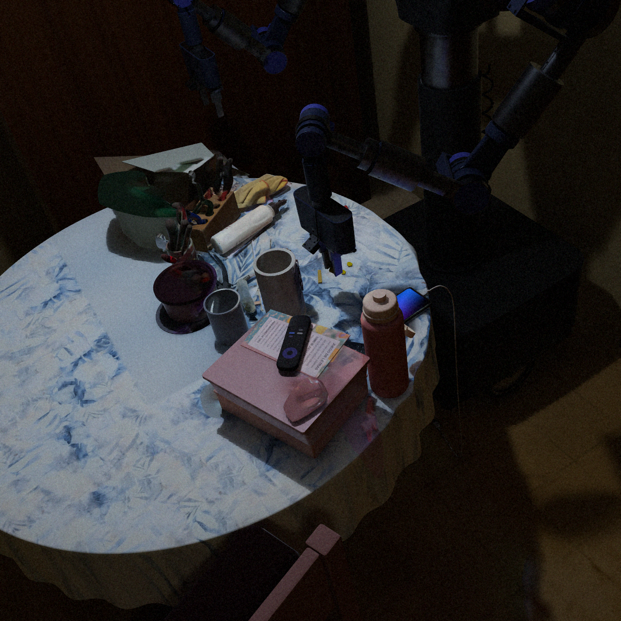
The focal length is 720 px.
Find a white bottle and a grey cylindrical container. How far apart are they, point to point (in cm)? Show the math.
White bottle: pixel (221, 241), depth: about 180.2 cm
Grey cylindrical container: pixel (283, 286), depth: about 153.1 cm
Difference across the image: about 20.6 cm
Depth difference = 180.2 - 153.1 = 27.1 cm
Total distance = sqrt(difference across the image^2 + depth difference^2) = sqrt(20.6^2 + 27.1^2) = 34.0 cm
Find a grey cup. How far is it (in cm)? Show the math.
Pixel: (229, 314)
Edge pixels: (210, 323), (243, 310)
Span in pixels = sqrt((243 - 210)^2 + (323 - 310)^2) = 35 px
True span: about 7.7 cm
Depth = focal length * true span / span in pixels = 720 * 7.7 / 35 = 158.4 cm
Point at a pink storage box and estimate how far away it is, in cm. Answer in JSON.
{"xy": [253, 372], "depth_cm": 136.1}
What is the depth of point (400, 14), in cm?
168.4
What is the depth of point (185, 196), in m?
1.929
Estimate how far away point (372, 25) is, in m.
2.815
